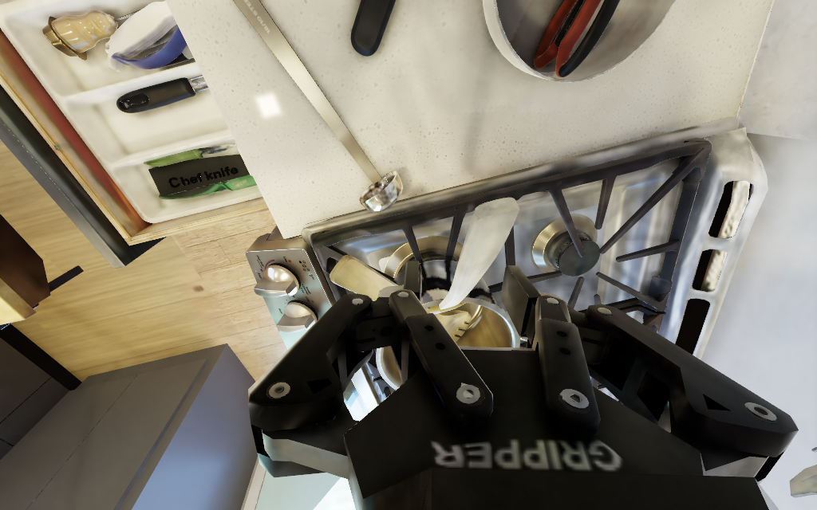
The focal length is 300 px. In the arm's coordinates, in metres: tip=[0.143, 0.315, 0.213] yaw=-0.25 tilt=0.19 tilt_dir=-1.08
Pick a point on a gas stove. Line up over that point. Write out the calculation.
Gas stove: pixel (696, 153)
Where the gripper would land: (412, 171)
Gap right in the image ≈ 0.342 m
Gap up in the image ≈ 0.035 m
Image right, in the arm's axes = (cos(yaw), sin(yaw)) = (cos(-0.25), sin(-0.25)) = (0.969, -0.247)
Image up, in the arm's axes = (-sin(yaw), cos(yaw)) = (0.247, 0.969)
Move = gap right · image right + gap up · image up = 0.342 · (0.969, -0.247) + 0.035 · (0.247, 0.969) = (0.340, -0.051) m
Goal = tip + move = (0.143, 0.315) + (0.340, -0.051) = (0.483, 0.264) m
Length of the move = √(0.340² + (-0.051)²) = 0.344 m
Lined up already (within 0.02 m)? 0.344 ≥ 0.02, so no
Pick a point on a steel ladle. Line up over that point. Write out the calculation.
Steel ladle: pixel (284, 52)
Where the gripper would land: (412, 171)
Gap right in the image ≈ -0.140 m
Gap up in the image ≈ 0.122 m
Image right, in the arm's axes = (cos(yaw), sin(yaw)) = (cos(-0.25), sin(-0.25)) = (0.969, -0.247)
Image up, in the arm's axes = (-sin(yaw), cos(yaw)) = (0.247, 0.969)
Move = gap right · image right + gap up · image up = -0.140 · (0.969, -0.247) + 0.122 · (0.247, 0.969) = (-0.106, 0.153) m
Goal = tip + move = (0.143, 0.315) + (-0.106, 0.153) = (0.037, 0.468) m
Length of the move = √((-0.106)² + 0.153²) = 0.186 m
Lined up already (within 0.02 m)? 0.186 ≥ 0.02, so no
